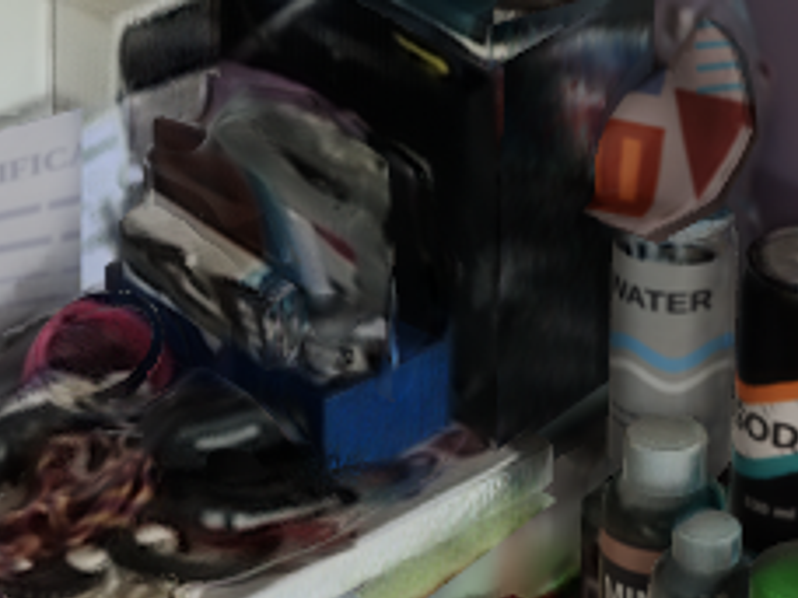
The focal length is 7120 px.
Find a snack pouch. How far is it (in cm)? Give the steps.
Position in the image: (705, 120)
Edges: (602, 221), (750, 73)
Size in the image = √((750 - 602)² + (221 - 73)²) = 209 px
Physical size ≈ 9.3 cm
Depth = focal length × physical size / size in the image = 7120 × 9.3 / 209 = 316.8 cm
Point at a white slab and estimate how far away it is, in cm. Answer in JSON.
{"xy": [313, 578], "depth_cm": 311.9}
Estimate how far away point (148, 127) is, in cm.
320.1
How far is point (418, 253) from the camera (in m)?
3.172
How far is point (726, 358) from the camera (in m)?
3.211
